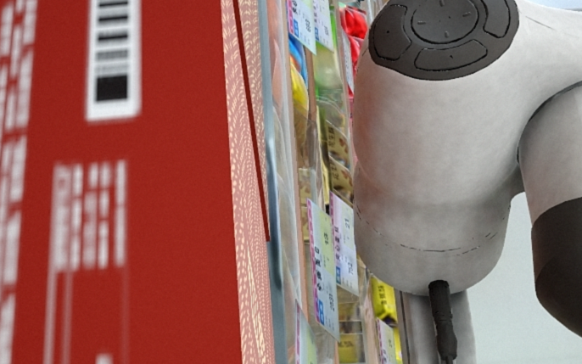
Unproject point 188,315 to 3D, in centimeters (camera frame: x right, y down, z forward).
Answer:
(-2.7, 3.5, 31.9)

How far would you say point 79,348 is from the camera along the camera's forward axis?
315 millimetres

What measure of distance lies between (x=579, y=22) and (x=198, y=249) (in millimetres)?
321

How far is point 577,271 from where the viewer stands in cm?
54.0

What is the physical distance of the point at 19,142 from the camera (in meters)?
0.36

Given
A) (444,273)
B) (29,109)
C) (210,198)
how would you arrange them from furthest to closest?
(444,273) > (29,109) > (210,198)

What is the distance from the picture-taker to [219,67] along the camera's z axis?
0.37 meters

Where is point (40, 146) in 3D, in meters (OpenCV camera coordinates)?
(-0.074, -0.011, 0.356)

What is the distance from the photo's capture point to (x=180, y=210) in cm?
33.9

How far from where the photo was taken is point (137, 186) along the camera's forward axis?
34.5cm

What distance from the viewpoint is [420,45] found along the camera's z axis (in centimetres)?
55.8

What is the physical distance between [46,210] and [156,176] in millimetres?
33

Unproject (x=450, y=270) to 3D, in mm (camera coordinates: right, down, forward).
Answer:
(87, 48, 657)

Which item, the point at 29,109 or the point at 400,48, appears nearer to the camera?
the point at 29,109

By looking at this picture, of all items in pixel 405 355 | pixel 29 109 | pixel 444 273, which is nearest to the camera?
pixel 29 109

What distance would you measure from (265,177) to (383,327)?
34.23 inches

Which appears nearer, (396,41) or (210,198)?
(210,198)

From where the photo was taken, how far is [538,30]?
56.7 cm

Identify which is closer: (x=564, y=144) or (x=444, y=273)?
(x=564, y=144)

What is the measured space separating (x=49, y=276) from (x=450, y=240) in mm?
341

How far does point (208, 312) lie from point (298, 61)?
1.04 m

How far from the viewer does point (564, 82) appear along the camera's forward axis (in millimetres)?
582
